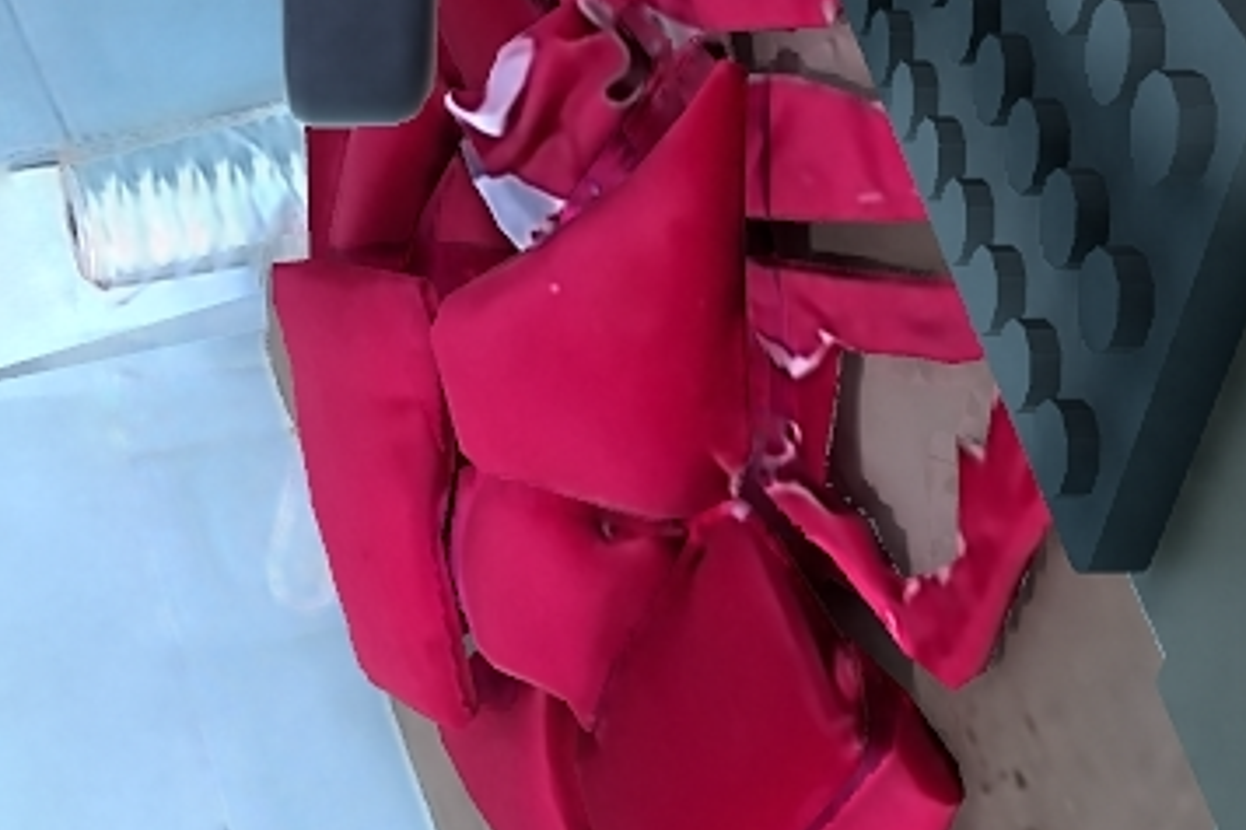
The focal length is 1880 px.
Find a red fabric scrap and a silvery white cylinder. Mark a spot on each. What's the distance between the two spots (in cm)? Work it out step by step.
Red fabric scrap: at (768, 674), depth: about 62.0 cm
Silvery white cylinder: at (201, 215), depth: about 113.2 cm
Offset across the image: about 31.6 cm
Depth offset = 113.2 - 62.0 = 51.2 cm
Total distance = sqrt(offset across the image^2 + depth offset^2) = sqrt(31.6^2 + 51.2^2) = 60.2 cm
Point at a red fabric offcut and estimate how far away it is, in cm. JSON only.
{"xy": [946, 628], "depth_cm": 57.9}
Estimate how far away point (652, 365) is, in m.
0.61
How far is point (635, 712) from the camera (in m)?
0.72
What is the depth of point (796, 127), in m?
0.58
